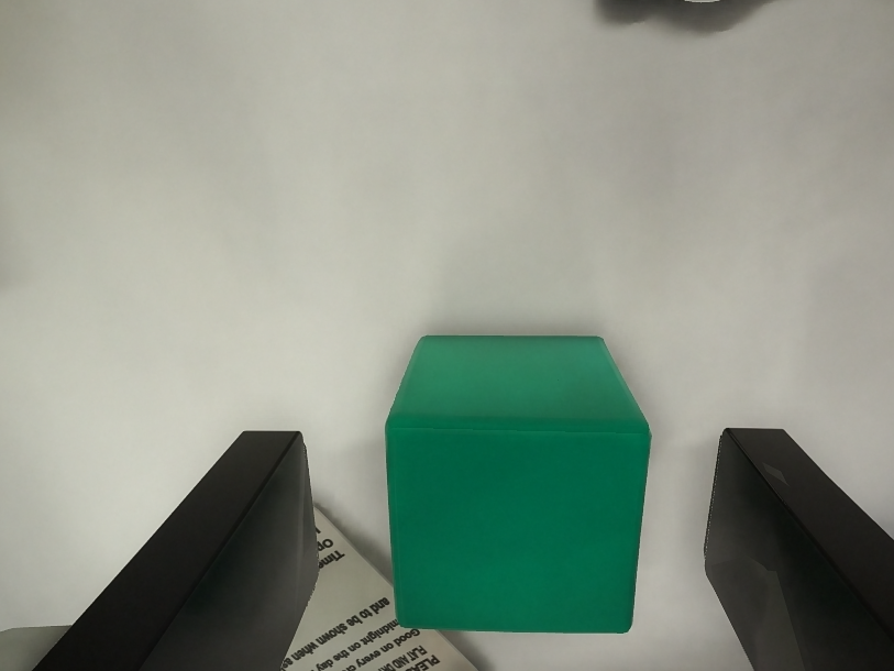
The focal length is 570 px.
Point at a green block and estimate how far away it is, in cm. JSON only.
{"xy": [544, 471], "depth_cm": 6.2}
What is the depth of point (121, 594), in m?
0.04
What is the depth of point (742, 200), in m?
0.08
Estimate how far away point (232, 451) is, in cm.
6.2
